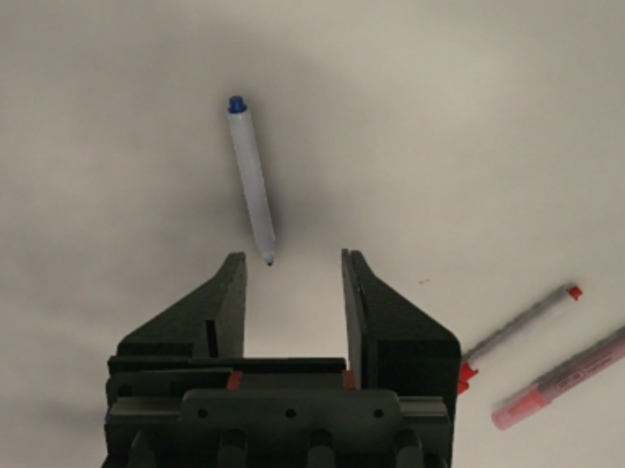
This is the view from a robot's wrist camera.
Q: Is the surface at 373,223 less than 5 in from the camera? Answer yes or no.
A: no
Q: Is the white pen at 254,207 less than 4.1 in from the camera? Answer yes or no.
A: no
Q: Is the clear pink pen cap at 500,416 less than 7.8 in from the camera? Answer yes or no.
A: no
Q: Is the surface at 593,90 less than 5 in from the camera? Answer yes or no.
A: no
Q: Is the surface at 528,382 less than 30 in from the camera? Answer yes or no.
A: yes
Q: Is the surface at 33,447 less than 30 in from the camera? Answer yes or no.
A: yes
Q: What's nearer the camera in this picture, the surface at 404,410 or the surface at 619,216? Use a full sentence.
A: Comparing how far the surface at 404,410 and the surface at 619,216 are from the camera, the nearer is the surface at 404,410.
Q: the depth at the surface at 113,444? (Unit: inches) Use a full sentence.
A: The camera is separated from the surface at 113,444 by 4.7 in.
